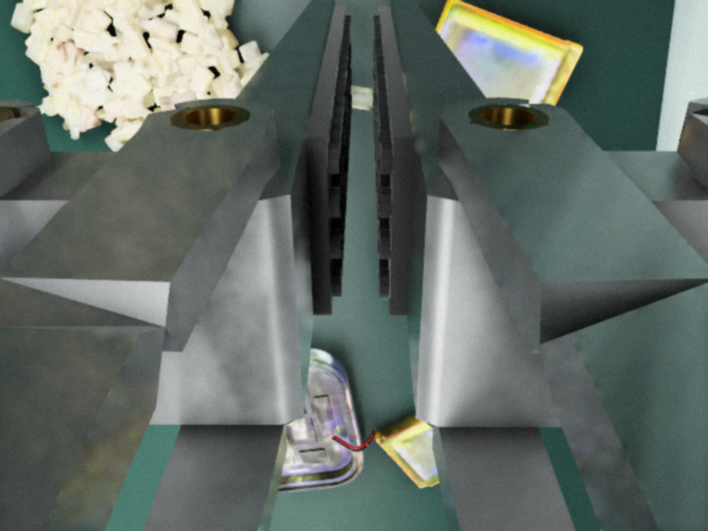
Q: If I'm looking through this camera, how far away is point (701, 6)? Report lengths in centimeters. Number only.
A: 14.5
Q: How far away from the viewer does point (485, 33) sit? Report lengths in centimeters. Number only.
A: 14.3
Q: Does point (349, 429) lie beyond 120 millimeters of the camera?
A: Yep
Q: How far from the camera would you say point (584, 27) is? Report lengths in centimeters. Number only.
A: 14.8
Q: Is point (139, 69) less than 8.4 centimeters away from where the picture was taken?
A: Nope
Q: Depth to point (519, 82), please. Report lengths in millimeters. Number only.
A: 148
